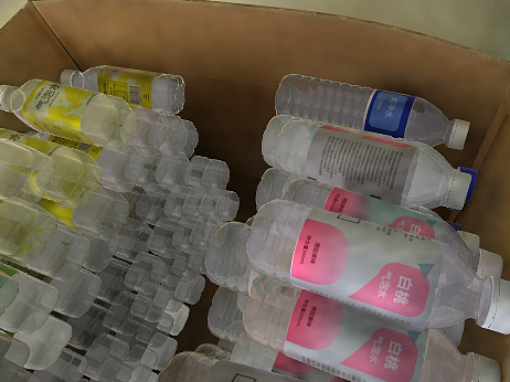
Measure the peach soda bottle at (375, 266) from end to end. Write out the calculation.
Real size ≈ 15.4 cm
Edges: (251, 225), (490, 305)
Apparent size = √((490 − 251)² + (305 − 225)²) = 252 px
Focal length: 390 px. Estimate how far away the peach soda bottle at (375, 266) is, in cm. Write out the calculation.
Depth = focal length × real size ÷ apparent size = 390 × 15.4 ÷ 252 = 23.8 cm
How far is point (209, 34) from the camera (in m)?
0.488
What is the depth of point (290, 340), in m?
0.262
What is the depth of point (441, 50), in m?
0.385
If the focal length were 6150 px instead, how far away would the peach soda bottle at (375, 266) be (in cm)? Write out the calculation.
Depth = focal length × real size ÷ apparent size = 6150 × 15.4 ÷ 252 = 375.8 cm
